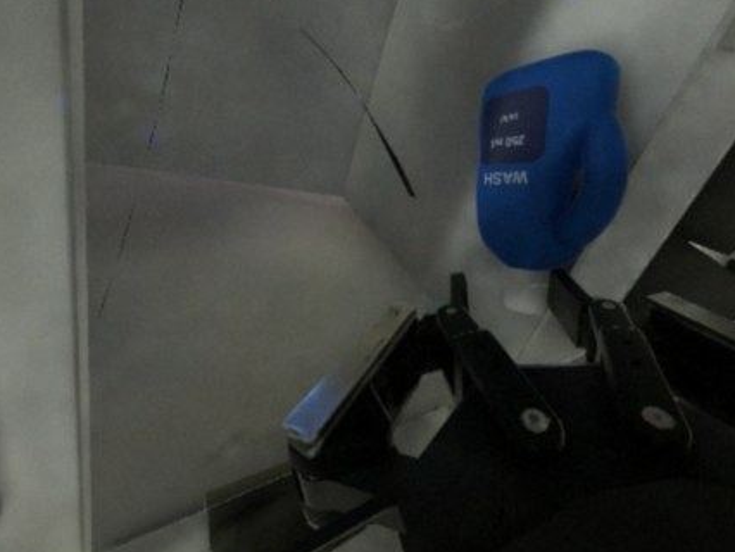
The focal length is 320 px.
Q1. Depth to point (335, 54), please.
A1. Seen from the camera, point (335, 54) lies at a depth of 29.1 centimeters.

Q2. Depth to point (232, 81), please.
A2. Seen from the camera, point (232, 81) lies at a depth of 28.5 centimeters.

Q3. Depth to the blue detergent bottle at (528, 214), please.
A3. Seen from the camera, the blue detergent bottle at (528, 214) lies at a depth of 13.7 centimeters.

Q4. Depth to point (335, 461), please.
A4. Seen from the camera, point (335, 461) lies at a depth of 7.9 centimeters.

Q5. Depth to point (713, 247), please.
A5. Seen from the camera, point (713, 247) lies at a depth of 21.9 centimeters.

